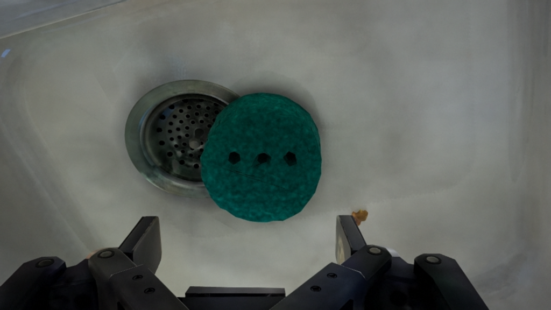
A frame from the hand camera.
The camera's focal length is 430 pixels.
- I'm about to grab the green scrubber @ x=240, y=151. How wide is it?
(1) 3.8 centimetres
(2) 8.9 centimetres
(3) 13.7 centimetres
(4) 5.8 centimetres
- (2)
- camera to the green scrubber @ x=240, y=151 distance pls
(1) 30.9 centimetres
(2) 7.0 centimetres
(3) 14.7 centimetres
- (1)
